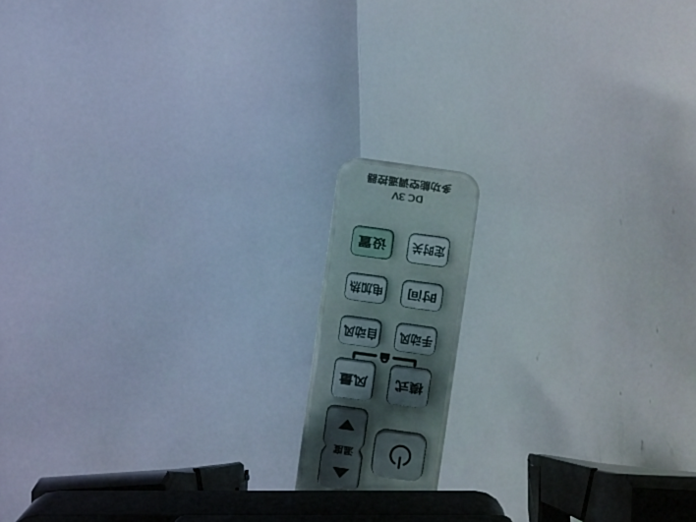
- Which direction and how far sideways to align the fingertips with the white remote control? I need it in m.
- Left 0.006 m.
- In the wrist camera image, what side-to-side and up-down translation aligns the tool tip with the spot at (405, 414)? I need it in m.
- Right 0.004 m, up 0.015 m.
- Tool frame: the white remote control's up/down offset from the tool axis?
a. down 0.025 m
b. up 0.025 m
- b
